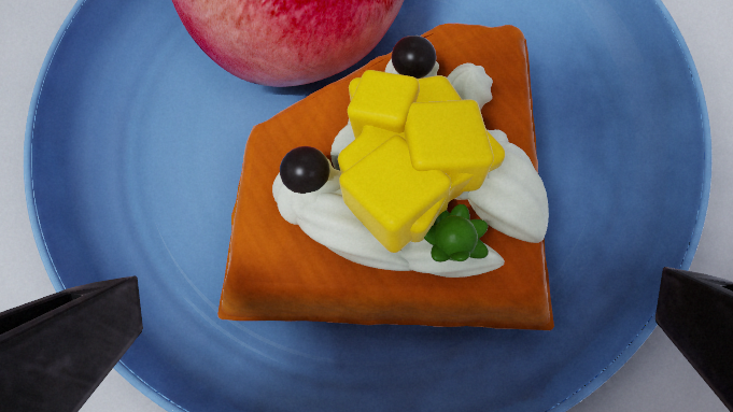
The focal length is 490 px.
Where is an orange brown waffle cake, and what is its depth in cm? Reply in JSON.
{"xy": [352, 236], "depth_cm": 10.8}
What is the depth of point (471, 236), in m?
0.106
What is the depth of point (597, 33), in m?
0.174
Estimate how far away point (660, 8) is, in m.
0.156
